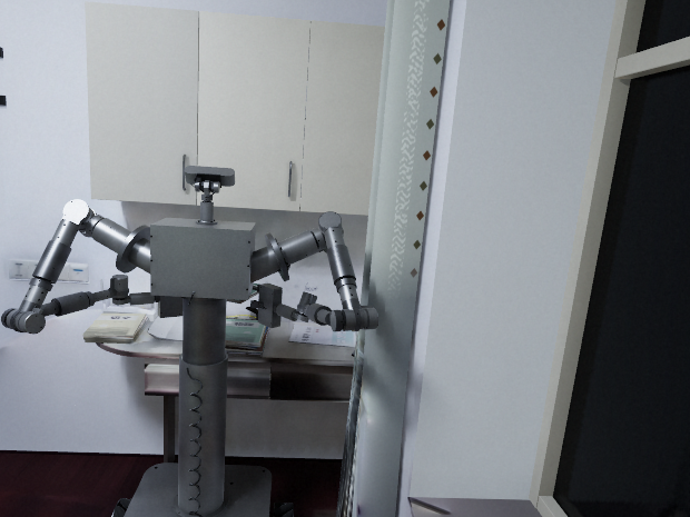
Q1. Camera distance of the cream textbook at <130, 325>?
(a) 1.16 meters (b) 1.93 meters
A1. b

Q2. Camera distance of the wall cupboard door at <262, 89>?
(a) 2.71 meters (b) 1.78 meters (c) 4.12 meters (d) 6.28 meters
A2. b

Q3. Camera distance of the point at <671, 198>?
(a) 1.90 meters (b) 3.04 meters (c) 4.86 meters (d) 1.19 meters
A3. d

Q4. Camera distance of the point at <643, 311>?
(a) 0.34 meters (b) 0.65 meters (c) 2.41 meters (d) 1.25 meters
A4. d

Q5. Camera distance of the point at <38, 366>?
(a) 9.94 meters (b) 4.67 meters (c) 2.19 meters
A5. c

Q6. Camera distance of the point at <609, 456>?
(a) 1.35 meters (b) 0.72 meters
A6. a

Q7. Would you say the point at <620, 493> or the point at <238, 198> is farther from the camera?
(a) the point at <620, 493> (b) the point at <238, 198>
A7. b

